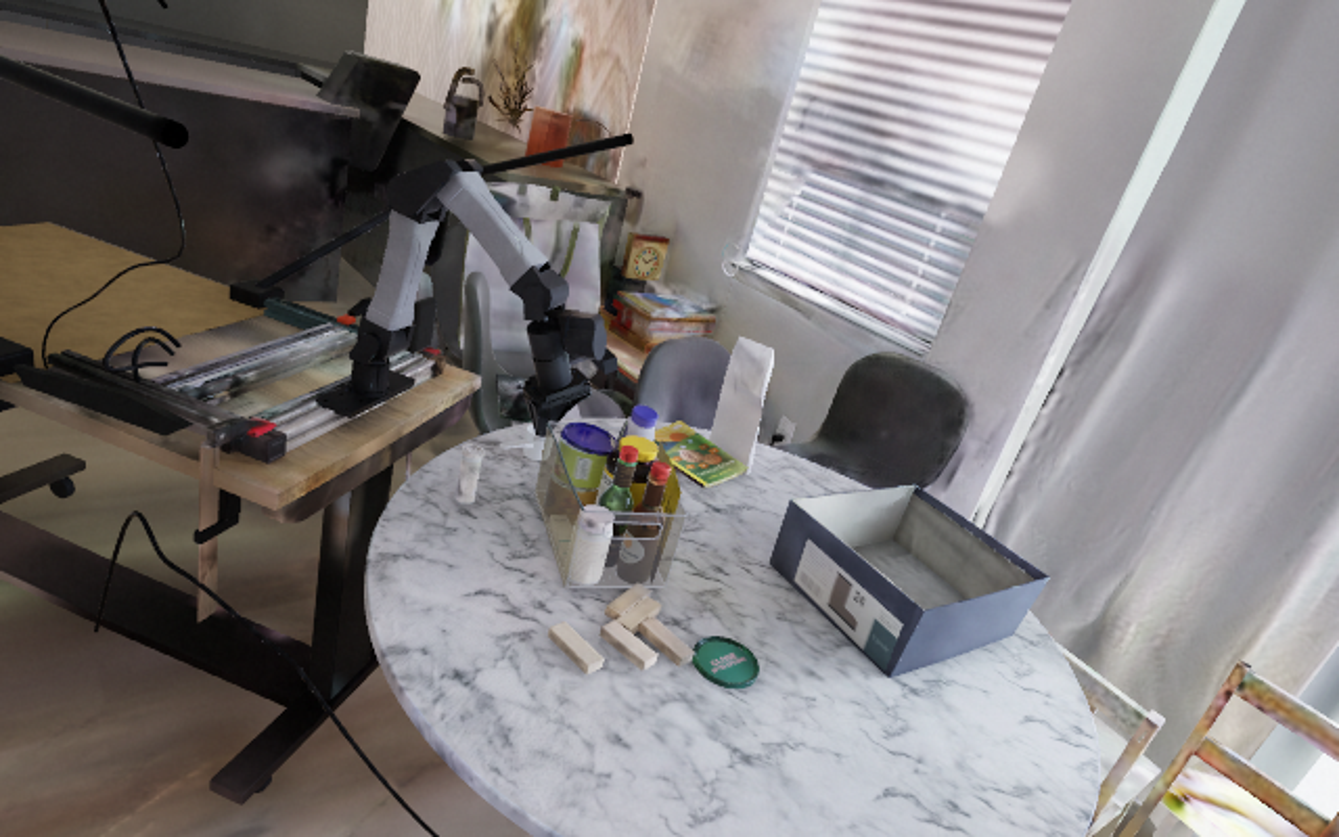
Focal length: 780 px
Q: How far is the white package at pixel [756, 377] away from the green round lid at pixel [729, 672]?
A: My estimate is 62.2 cm.
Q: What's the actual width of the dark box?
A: Probably around 36.3 cm.
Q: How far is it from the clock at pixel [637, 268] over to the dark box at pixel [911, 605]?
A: I get 238.6 cm.
